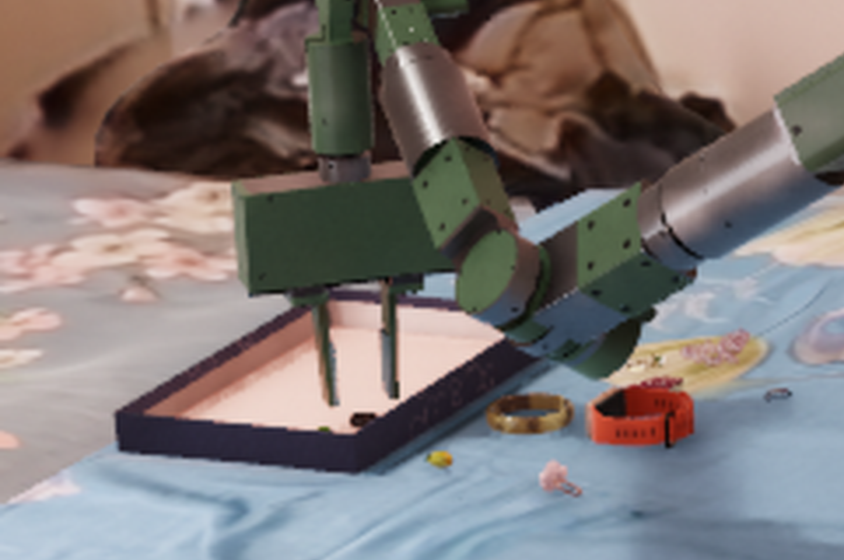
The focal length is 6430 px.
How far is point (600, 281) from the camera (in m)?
4.151
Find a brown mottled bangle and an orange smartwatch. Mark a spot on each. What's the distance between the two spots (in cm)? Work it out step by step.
Brown mottled bangle: at (513, 425), depth ≈ 448.1 cm
Orange smartwatch: at (670, 421), depth ≈ 443.7 cm
Difference in the image plane ≈ 11.1 cm
Depth difference = 448.1 − 443.7 = 4.4 cm
Distance = √(difference in the image plane² + depth difference²) = √(11.1² + 4.4²) = 11.9 cm
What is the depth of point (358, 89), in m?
4.432
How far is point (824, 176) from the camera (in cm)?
406.3
